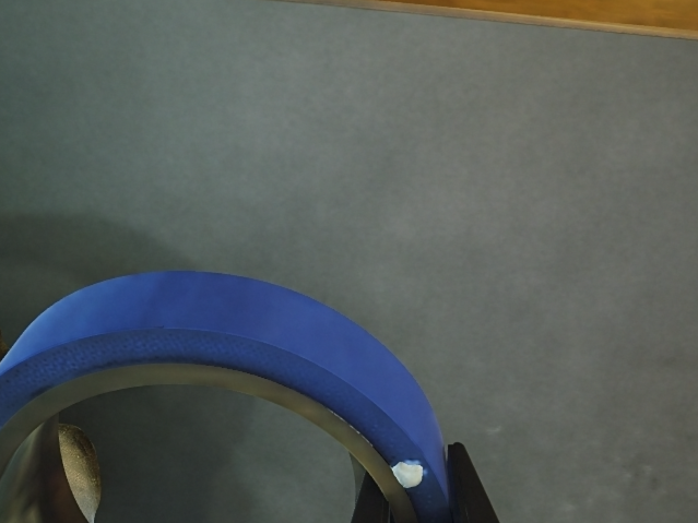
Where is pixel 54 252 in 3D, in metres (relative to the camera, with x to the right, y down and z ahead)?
(-0.084, -0.002, 0.238)

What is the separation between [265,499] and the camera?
263mm

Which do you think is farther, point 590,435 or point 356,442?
point 590,435

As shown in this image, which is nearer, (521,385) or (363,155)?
(363,155)

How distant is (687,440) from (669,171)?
8.5 cm

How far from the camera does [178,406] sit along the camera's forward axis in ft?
0.831

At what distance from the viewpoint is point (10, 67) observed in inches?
8.74

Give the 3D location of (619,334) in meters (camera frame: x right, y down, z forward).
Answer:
(0.079, 0.021, 0.240)

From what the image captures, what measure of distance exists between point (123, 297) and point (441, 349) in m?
0.121

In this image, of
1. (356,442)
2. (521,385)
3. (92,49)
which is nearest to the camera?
(356,442)

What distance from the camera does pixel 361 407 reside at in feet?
0.447

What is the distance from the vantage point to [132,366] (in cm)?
13.4

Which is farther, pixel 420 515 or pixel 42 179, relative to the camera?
pixel 42 179

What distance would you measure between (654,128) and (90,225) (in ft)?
0.516

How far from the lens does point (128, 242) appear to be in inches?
9.32

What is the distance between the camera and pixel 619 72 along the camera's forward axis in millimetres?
216

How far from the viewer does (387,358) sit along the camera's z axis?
15.5cm

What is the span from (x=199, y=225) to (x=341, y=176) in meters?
0.042

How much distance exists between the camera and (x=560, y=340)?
0.793 feet

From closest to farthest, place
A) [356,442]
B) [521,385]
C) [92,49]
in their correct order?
[356,442], [92,49], [521,385]

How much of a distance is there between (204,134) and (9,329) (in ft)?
0.277

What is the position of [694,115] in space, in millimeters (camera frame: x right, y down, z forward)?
(92, -39, 219)

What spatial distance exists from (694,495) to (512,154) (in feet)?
0.412
